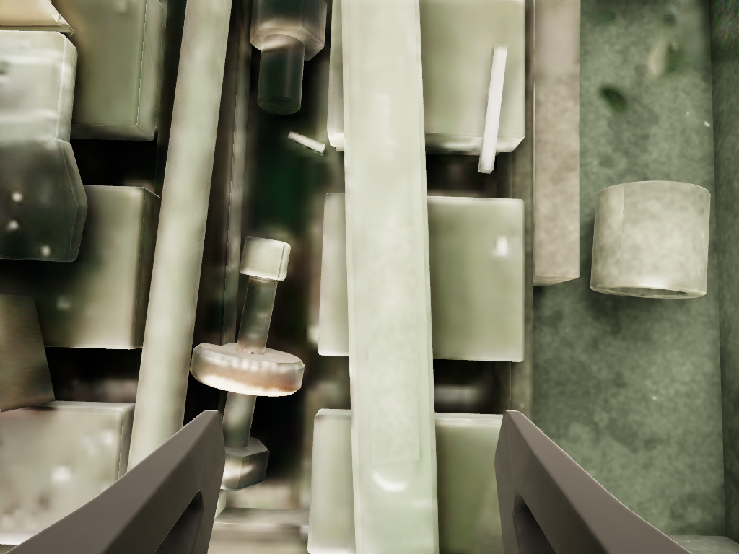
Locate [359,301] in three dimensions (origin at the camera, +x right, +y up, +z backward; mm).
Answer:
(-3, -6, -143)

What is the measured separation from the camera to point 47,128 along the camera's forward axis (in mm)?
146

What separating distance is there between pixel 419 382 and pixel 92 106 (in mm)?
121

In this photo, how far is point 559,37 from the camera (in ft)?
0.57

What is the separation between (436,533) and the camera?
0.452ft

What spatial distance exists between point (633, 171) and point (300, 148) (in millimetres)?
121

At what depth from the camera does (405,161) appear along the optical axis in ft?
0.48

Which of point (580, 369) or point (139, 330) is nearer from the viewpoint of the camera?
point (139, 330)

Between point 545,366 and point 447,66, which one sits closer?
point 447,66

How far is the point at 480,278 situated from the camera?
153mm

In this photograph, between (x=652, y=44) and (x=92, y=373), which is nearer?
(x=92, y=373)

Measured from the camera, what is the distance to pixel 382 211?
145mm

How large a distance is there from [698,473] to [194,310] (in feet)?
0.58

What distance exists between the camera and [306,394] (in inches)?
7.16

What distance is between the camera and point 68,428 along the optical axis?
0.15m

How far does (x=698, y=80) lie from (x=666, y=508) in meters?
0.15

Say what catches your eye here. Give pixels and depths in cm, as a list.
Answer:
- small white bar (321, 149): 18.6 cm
- thin white bar (493, 72): 15.5 cm
- large wrench (379, 304): 14.2 cm
- dark bolt (289, 37): 17.5 cm
- long ring spanner (195, 143): 15.5 cm
- metal bolt (266, 372): 15.2 cm

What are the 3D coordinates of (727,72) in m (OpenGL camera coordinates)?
(0.127, 0.073, -0.197)
